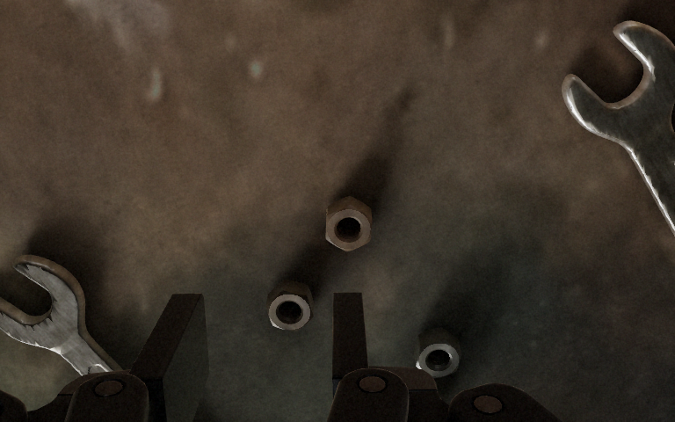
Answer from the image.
depth to the wrench located at (63, 328):
238mm.
the metal nut located at (424, 341) camera range:
238mm.
estimated depth of the brown nut located at (364, 217):
218mm.
nearer of the spot at (455, 393) and the spot at (259, 25):
The spot at (259, 25).
the spot at (562, 332) camera distance:
245mm.
the spot at (250, 38) depth value:
205mm.
the spot at (16, 160) depth (from camera):
221mm.
